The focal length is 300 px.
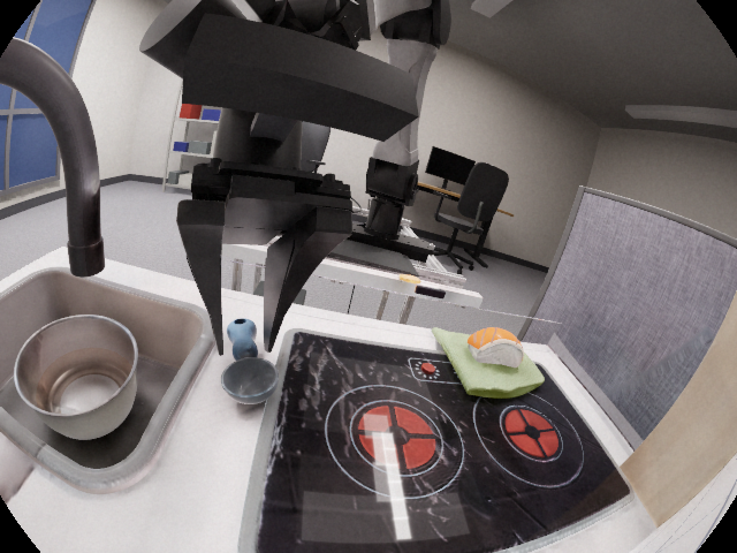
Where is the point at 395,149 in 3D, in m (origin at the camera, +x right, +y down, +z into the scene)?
(0.041, -0.195, 0.422)

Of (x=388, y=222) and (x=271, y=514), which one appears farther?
(x=388, y=222)

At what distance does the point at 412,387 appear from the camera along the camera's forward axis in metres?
0.213

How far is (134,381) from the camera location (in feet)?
0.545

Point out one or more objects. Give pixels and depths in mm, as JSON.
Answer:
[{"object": "silver metal bowl", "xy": [74, 379], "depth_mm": 162}, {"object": "green napkin", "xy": [466, 368], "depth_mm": 236}, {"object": "blue handled spoon", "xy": [245, 384], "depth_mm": 175}]

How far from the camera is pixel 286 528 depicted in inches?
3.74

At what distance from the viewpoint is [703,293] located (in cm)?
17.5

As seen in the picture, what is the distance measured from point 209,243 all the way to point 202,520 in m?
0.130

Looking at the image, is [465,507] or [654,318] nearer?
[465,507]

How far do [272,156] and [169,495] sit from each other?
182 millimetres

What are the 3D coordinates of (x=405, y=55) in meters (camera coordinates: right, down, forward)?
(0.052, -0.308, 0.331)

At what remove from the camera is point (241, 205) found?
0.123 m

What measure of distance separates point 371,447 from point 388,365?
8.5 centimetres

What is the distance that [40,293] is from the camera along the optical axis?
171 millimetres

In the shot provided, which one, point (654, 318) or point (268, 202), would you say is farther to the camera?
point (654, 318)

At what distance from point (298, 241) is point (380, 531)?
0.503 feet

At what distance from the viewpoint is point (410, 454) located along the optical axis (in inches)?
6.04

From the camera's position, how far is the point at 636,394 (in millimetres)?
241
